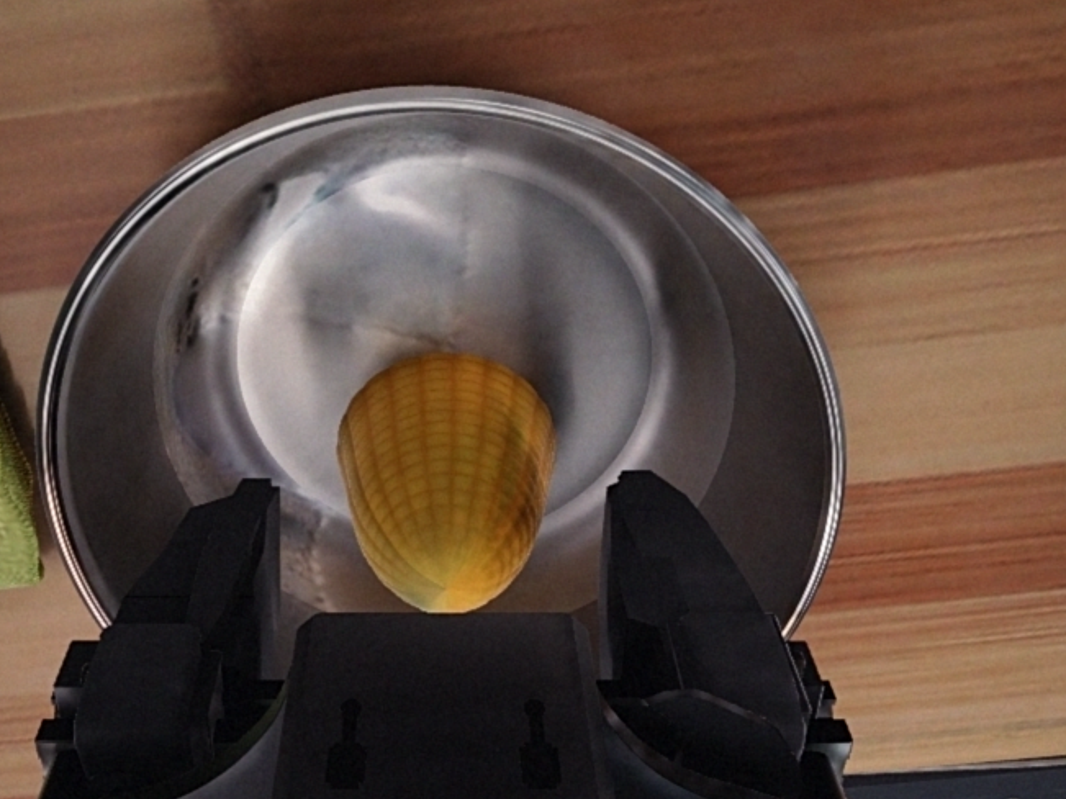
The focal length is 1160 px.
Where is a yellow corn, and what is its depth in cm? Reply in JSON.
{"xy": [452, 482], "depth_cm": 18.2}
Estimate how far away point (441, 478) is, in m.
0.182
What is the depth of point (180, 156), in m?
0.190
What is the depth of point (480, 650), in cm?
10.6
